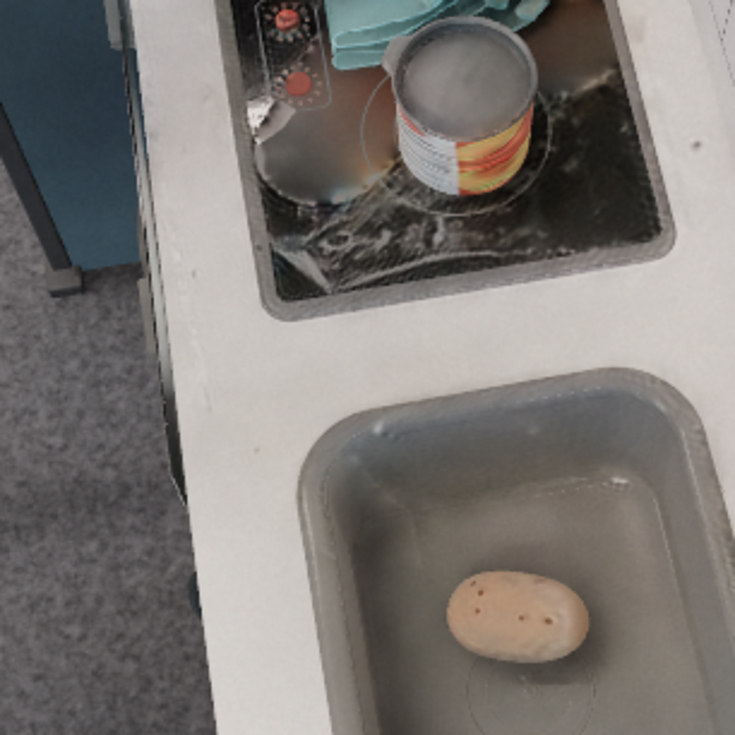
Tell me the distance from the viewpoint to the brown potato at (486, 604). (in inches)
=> 30.8
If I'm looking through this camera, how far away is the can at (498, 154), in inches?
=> 31.6
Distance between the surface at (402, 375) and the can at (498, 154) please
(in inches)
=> 4.3
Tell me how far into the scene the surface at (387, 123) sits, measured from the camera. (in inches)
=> 33.5
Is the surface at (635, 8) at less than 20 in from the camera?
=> no
